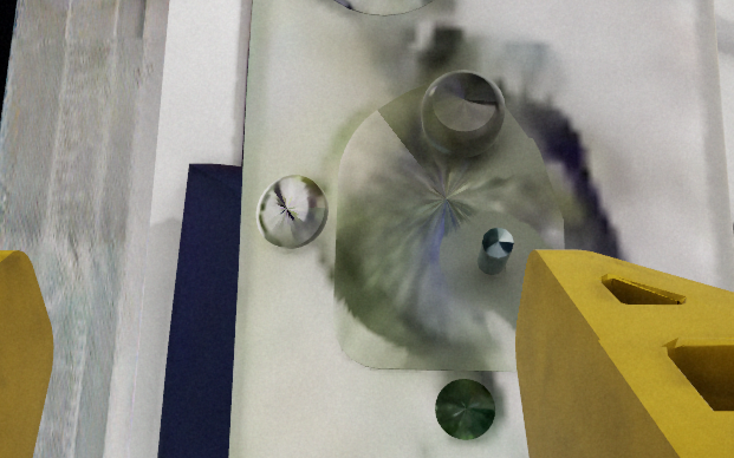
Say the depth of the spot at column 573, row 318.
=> 2.7 inches.
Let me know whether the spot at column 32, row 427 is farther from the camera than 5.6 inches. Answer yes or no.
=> No.
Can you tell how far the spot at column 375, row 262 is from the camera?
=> 6.9 inches.
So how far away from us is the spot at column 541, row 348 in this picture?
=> 3.2 inches.
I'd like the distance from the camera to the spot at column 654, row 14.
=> 7.3 inches.
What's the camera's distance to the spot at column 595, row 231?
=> 6.8 inches.
